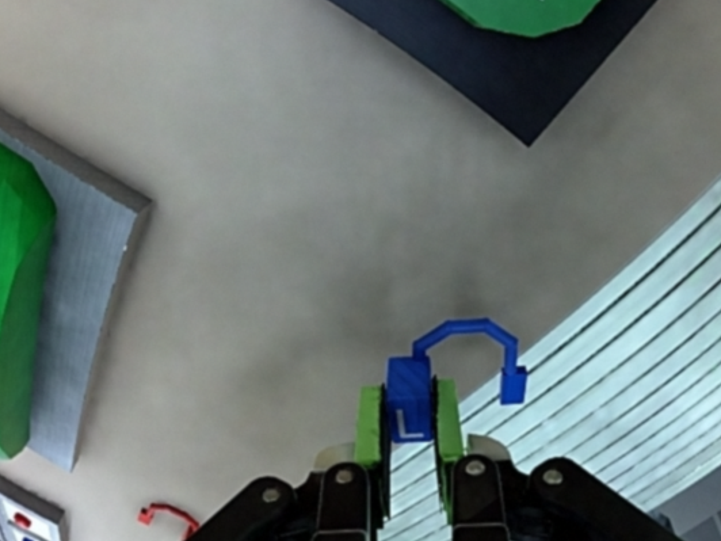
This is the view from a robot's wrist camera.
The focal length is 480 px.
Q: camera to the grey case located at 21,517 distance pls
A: Depth: 297 millimetres.
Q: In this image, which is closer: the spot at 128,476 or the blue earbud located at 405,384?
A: The blue earbud located at 405,384 is the nearer one.
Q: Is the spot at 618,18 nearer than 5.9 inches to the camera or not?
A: Yes
